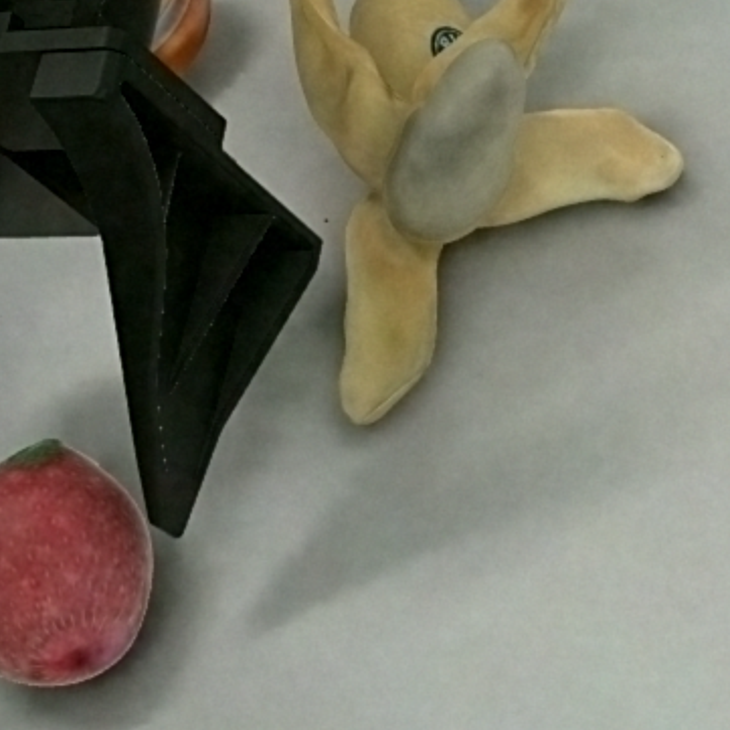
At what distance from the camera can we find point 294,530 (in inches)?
29.25

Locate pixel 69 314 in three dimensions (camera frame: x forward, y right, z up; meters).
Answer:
(0.836, -0.082, 0.014)

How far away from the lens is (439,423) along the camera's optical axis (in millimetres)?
752

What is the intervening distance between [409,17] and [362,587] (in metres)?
0.173

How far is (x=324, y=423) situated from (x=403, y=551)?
0.182 feet

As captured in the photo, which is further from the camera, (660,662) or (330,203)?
(330,203)

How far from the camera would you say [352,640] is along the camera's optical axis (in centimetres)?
71.0

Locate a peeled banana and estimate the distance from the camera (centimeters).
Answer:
(464, 138), 73.9 centimeters

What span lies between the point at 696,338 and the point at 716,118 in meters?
0.083

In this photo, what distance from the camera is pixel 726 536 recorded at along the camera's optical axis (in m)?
0.691

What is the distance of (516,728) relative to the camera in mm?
672

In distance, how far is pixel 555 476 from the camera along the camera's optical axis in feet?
2.376

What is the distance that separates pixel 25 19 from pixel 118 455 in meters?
0.154

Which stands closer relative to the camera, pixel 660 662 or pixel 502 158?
pixel 660 662

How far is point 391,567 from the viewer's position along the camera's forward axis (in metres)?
0.722

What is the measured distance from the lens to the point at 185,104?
2.203ft

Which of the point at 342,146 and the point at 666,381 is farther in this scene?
the point at 342,146

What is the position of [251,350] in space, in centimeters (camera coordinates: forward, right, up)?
(72.2, -2.7, 0.3)
